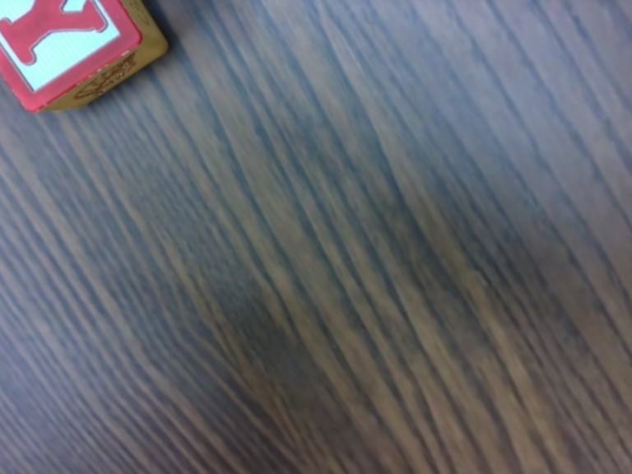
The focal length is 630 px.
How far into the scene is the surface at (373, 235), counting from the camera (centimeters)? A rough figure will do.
17 centimeters
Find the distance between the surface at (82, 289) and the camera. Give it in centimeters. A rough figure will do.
17 centimeters
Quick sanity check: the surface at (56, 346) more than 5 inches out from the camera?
Yes
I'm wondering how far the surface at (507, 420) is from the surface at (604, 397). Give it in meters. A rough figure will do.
0.03 meters
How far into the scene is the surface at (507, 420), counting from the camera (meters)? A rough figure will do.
0.19 meters
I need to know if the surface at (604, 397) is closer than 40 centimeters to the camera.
Yes
